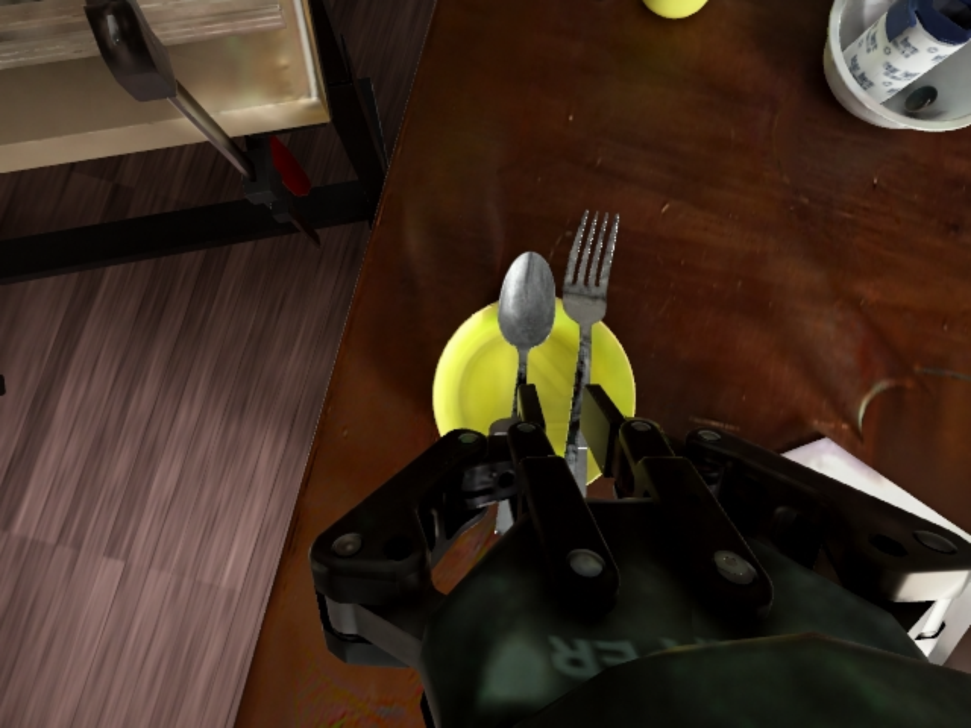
The gripper should point straight at the silver fork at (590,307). How far must it move in each in-plane direction? [mm] Tell me briefly. -> You'd go 32 mm right and 26 mm up.
The gripper should point straight at the surface at (377,290). How far must it move in each in-plane direction? [mm] Tell me briefly. -> You'd go 108 mm left and 27 mm up.
The gripper should point straight at the silver spoon. How far must it move in each in-plane direction? [mm] Tell me briefly. -> You'd go 4 mm left and 18 mm up.
The gripper should point straight at the surface at (861,298). How far must it move in each in-plane direction? [mm] Tell me briefly. -> You'd go 249 mm right and 20 mm up.
The gripper should point straight at the surface at (502,34). How far must it move in each in-plane direction? [mm] Tell me briefly. -> You'd go 17 mm left and 207 mm up.
What is the remaining forward travel for the fingers to reach the silver fork? [mm] Tell me briefly. -> The silver fork is 80 mm ahead.
Would a 290 mm advance of the TCP along its approach vector fall short of the surface at (861,298)? -> No.
